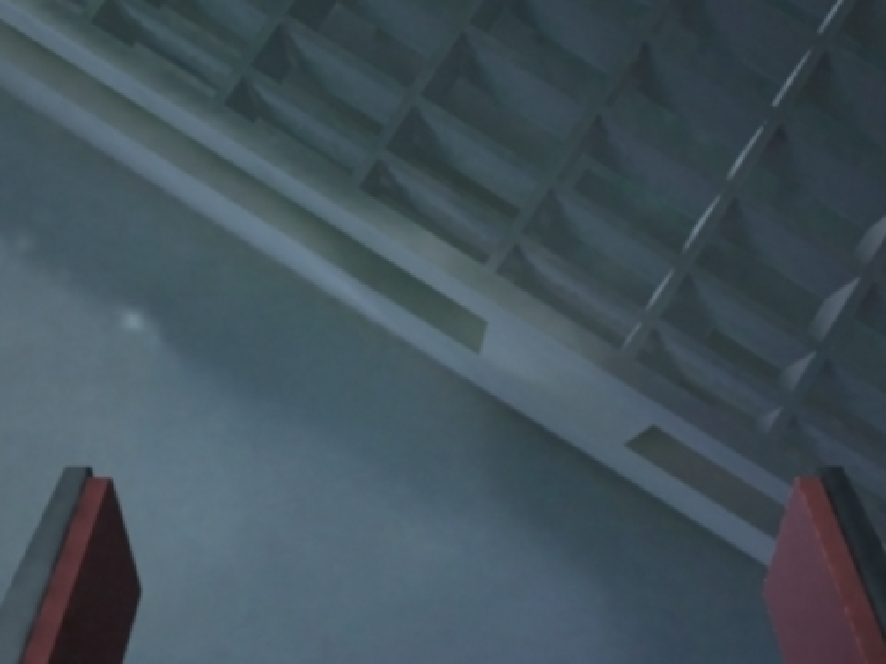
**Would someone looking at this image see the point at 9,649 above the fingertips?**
No.

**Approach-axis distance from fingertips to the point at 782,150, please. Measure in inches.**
The point at 782,150 is 10.4in ahead.

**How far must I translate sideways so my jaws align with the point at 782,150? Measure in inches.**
4.9in right, roughly.

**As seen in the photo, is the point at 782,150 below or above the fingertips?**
The point at 782,150 appears above the fingertips in the photo.

